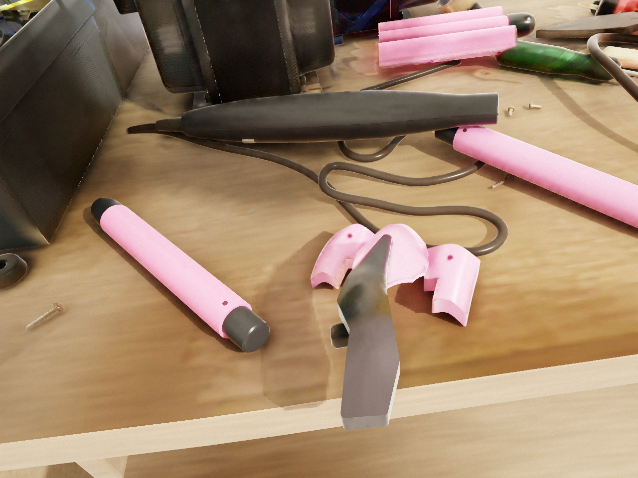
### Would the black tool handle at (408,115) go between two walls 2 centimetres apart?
no

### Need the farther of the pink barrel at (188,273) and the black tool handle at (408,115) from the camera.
the black tool handle

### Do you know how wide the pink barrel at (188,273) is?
1.9 centimetres

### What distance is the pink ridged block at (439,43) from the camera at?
37.3 centimetres

